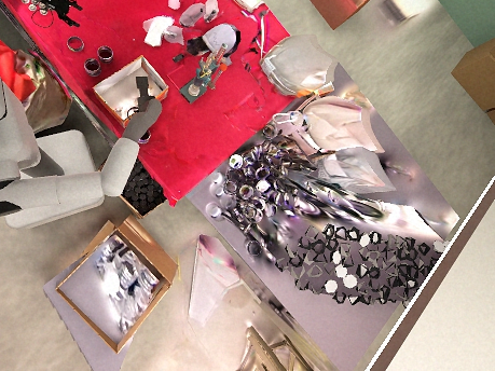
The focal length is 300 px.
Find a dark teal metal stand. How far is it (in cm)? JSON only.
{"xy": [197, 86], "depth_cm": 153.1}
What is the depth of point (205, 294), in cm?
211.9
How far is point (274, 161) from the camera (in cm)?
161.6
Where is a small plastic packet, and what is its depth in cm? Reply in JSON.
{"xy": [212, 2], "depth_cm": 171.6}
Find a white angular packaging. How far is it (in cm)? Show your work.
Position in the image: (156, 24)
Edge pixels: (159, 16), (159, 46)
Apparent size = 46 - 16 = 30 px
Physical size ≈ 17.1 cm
Depth = focal length × physical size / apparent size = 300 × 17.1 / 30 = 171.0 cm
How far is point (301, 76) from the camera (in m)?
1.739
